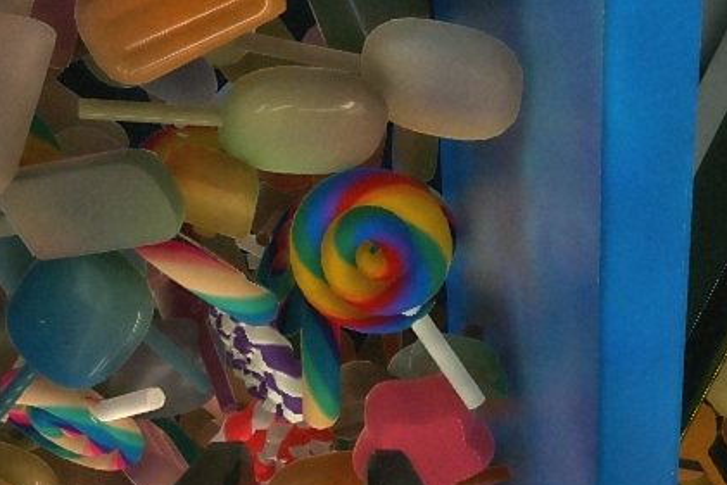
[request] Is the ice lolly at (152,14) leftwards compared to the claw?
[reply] yes
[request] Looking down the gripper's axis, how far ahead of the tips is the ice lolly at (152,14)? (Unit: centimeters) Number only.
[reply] 4.7
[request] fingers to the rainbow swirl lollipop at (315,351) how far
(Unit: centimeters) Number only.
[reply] 3.8
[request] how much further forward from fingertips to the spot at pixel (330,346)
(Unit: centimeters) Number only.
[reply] 3.1
